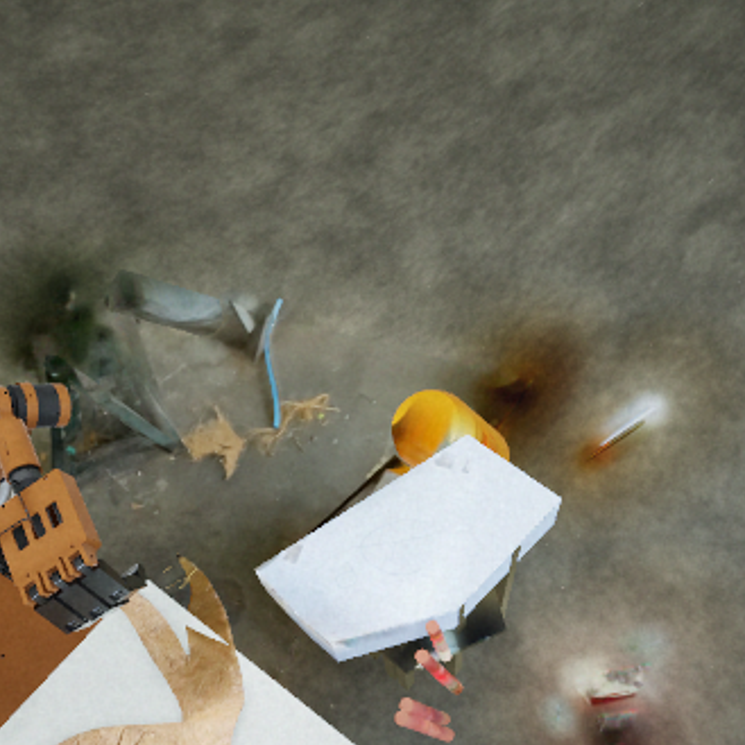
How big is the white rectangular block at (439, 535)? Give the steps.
Physical size ~ 53.7 cm
Endpoints: (303, 622), (531, 478)
Size in pixels = sqrt((531 - 303)**2 + (622 - 478)**2) = 270 px
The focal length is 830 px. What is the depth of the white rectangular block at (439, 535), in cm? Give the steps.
Depth = focal length * physical size / size in pixels = 830 * 53.7 / 270 = 165.1 cm
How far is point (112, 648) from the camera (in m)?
1.48
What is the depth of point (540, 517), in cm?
163.2
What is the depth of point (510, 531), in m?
1.62
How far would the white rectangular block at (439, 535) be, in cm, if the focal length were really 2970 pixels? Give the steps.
Depth = focal length * physical size / size in pixels = 2970 * 53.7 / 270 = 590.7 cm
